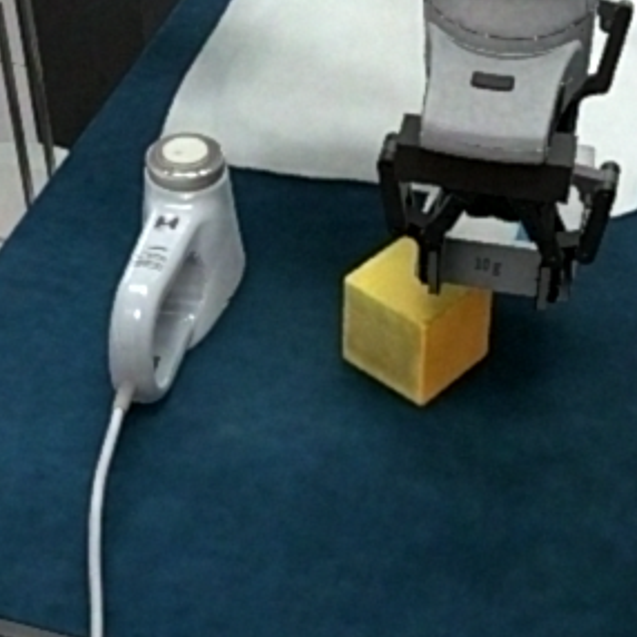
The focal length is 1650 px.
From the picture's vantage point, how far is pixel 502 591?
973 millimetres

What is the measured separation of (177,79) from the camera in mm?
1382

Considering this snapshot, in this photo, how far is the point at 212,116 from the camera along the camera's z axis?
1336 mm

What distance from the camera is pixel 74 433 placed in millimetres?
1076

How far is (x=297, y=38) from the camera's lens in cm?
141.4

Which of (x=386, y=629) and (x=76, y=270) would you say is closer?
(x=386, y=629)

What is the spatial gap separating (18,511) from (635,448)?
0.394m

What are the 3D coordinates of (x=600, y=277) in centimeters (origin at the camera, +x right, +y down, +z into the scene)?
(20.3, -3.0, 118.8)

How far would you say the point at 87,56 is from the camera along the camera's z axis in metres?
1.704

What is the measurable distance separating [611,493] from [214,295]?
30.7cm

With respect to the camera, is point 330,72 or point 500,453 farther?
point 330,72

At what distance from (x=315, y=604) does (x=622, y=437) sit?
0.793 ft

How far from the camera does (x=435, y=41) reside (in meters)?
0.842

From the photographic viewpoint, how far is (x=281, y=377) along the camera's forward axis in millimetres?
1114

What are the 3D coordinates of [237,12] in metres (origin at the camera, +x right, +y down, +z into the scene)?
(-0.070, -0.263, 1.452)

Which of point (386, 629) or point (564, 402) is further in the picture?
point (564, 402)

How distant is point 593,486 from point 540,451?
0.044 m
